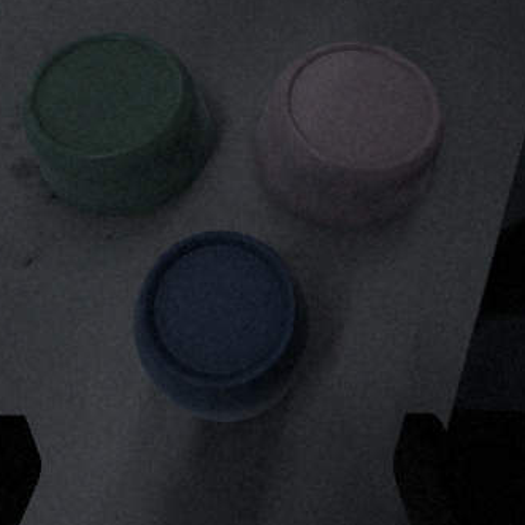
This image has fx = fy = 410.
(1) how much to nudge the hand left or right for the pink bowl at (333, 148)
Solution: right by 2.2 inches
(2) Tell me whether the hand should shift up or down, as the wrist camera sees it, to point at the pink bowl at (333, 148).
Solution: up
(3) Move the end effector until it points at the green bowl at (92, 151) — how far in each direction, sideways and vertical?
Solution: left by 2.9 inches, then up by 0.9 inches
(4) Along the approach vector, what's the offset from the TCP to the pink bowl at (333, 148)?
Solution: ~5.4 inches
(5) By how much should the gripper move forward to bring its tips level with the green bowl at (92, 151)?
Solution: ~5.2 inches
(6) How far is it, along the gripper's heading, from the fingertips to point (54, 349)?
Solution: ~3.6 inches
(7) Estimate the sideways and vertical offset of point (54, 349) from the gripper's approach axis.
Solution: left by 3.8 inches, then down by 3.0 inches
